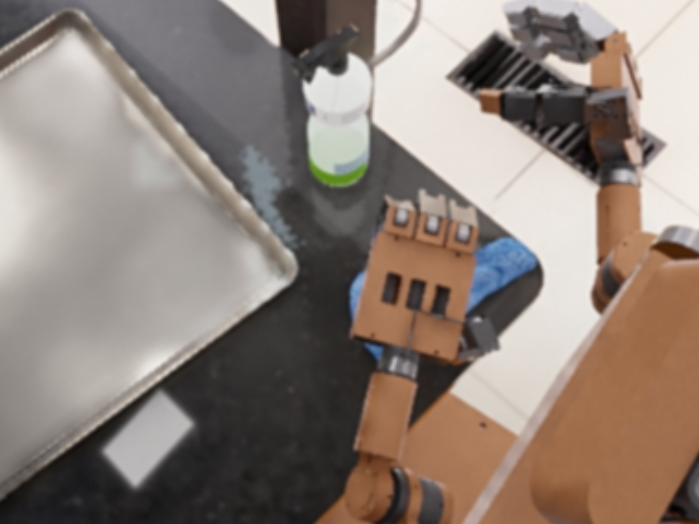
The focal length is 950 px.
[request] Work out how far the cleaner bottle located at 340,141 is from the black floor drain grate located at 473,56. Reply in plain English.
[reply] Straight-line distance, the cleaner bottle located at 340,141 to the black floor drain grate located at 473,56: 4.0 ft.
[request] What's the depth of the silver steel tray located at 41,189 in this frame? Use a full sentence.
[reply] Measured from the camera, the silver steel tray located at 41,189 is 4.3 ft away.
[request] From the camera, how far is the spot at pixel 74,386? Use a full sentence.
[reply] The image puts the spot at pixel 74,386 at a depth of 3.9 ft.
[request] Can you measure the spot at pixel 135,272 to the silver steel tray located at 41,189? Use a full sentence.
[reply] The vector from the spot at pixel 135,272 to the silver steel tray located at 41,189 has a length of 0.6 ft.
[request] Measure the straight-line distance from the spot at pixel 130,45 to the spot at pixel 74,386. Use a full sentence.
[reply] The spot at pixel 130,45 and the spot at pixel 74,386 are 1.8 ft apart.
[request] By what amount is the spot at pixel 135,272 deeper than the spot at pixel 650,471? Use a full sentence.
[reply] The difference in camera distance, the spot at pixel 135,272 minus the spot at pixel 650,471, is 2.7 ft.
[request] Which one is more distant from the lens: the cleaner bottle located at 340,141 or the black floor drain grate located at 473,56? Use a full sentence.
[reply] Comparing the black floor drain grate located at 473,56 and the cleaner bottle located at 340,141, the more distant object is the black floor drain grate.
